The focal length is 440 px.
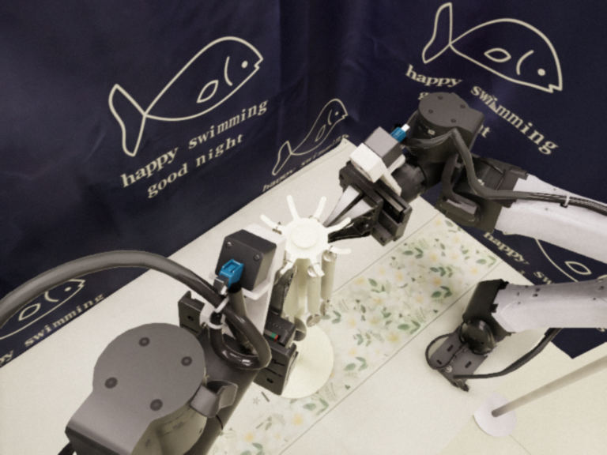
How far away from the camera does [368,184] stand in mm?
511

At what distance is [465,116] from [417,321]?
1.528ft

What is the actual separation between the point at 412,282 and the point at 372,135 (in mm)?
499

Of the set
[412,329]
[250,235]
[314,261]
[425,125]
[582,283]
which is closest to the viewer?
[250,235]

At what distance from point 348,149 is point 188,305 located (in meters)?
0.795

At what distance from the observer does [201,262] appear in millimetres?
895

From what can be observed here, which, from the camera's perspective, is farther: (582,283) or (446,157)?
(582,283)

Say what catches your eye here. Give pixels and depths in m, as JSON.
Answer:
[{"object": "hanging scoop", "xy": [313, 310], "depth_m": 0.518}]

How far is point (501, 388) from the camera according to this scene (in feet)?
4.885

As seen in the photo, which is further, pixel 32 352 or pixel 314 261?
pixel 32 352

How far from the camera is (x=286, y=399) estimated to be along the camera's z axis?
754mm

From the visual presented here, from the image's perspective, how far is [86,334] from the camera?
811mm

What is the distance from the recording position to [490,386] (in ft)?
2.527

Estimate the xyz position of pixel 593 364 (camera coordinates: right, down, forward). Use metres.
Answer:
(0.625, 0.295, 0.939)

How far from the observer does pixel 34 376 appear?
0.769 metres

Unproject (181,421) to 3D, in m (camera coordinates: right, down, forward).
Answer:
(-0.064, 0.101, 0.227)

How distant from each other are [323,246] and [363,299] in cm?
44.0

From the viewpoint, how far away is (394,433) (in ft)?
2.388
